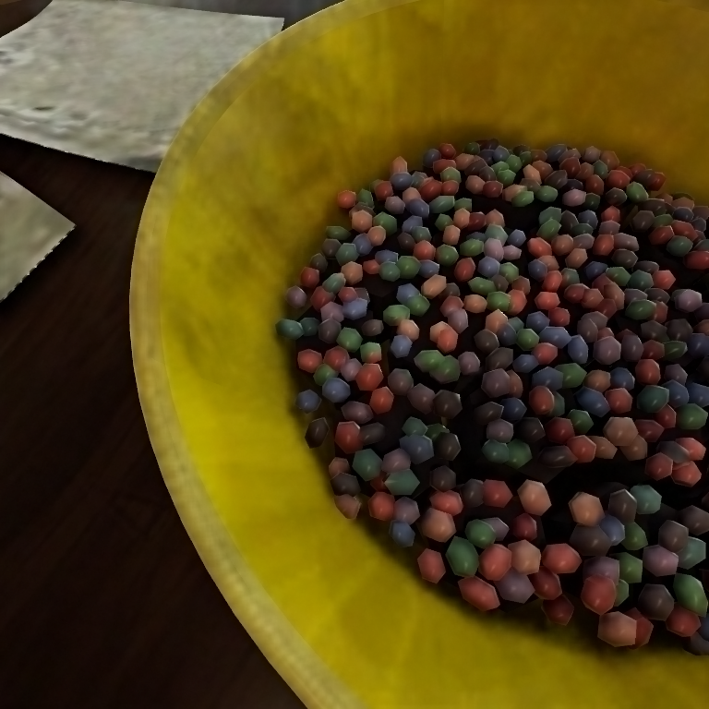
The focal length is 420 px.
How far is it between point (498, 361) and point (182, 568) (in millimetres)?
92

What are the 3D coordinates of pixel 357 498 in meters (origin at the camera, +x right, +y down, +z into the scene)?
(0.001, 0.033, 0.096)

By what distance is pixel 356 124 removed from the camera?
0.383 ft

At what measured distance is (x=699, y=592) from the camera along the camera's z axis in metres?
0.08

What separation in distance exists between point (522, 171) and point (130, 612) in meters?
0.16

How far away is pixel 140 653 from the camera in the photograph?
96 millimetres

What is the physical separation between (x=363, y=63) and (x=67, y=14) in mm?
208

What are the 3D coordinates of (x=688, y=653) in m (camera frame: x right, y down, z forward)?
(0.060, 0.054, 0.075)

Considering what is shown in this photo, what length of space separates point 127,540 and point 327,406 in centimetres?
6.1

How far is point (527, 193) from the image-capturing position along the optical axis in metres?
0.12

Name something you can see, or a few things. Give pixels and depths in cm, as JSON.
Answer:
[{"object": "small multicoloured pebbles", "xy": [388, 443], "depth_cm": 9.2}]

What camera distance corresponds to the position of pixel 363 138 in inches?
4.73

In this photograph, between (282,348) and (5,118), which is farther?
(5,118)

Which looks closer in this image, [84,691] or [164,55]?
[84,691]

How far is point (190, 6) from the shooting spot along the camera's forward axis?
0.23 metres

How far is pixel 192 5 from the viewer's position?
0.23m

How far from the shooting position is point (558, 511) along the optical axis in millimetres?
92

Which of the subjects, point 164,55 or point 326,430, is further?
point 164,55
